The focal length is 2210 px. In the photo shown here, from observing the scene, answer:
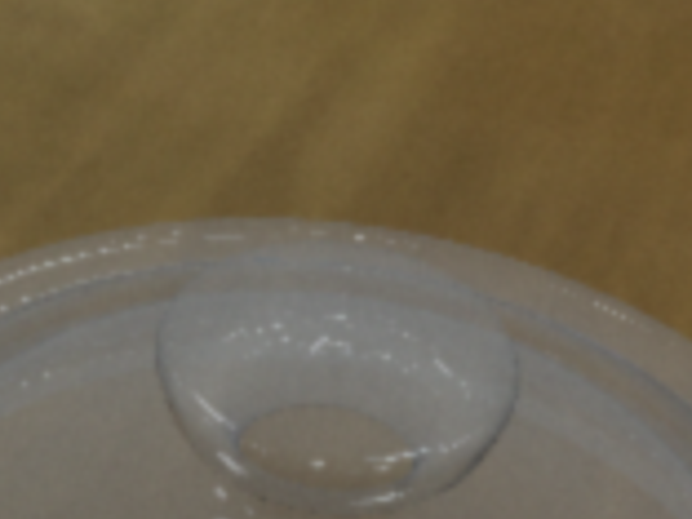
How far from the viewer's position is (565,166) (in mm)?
241

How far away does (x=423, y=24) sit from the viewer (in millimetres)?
263

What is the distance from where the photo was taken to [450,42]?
260 mm

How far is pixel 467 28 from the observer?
0.862ft

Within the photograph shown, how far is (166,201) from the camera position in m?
0.229

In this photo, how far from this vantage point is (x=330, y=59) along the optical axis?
254mm

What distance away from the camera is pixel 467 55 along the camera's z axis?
25.8cm
